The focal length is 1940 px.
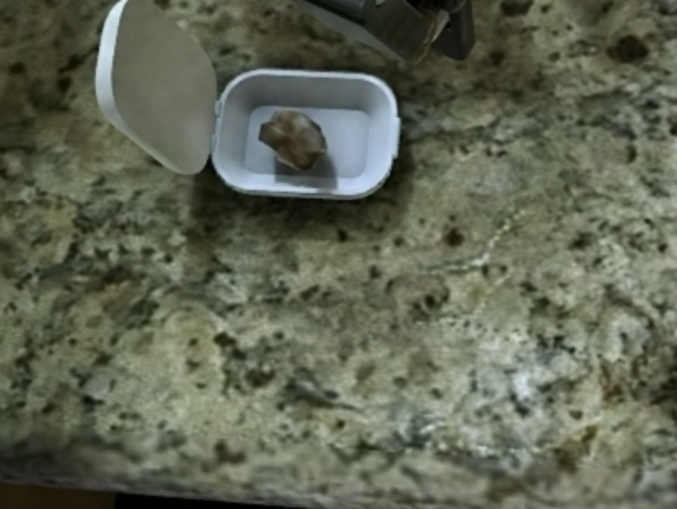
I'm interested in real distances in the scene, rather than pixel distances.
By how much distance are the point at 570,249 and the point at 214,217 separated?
11.7 cm

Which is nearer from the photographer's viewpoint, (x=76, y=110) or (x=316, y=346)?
(x=316, y=346)

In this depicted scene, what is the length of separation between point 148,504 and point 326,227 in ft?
3.33

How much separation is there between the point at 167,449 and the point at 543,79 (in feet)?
0.57

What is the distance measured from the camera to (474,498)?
602mm

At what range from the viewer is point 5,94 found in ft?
2.19

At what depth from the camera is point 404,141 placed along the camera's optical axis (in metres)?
0.64

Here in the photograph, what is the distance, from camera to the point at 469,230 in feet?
2.07

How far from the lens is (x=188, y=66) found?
2.064 ft

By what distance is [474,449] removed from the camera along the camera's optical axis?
0.60m

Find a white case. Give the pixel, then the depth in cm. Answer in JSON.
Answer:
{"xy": [180, 130], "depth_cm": 62.1}

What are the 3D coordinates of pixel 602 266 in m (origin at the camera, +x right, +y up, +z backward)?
(0.084, -0.004, -0.620)

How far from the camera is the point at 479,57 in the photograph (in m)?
0.65

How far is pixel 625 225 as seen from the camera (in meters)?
0.62

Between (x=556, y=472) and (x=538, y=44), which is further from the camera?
(x=538, y=44)

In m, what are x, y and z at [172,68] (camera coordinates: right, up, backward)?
(-0.053, 0.059, -0.620)

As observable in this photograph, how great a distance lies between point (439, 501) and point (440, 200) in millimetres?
99
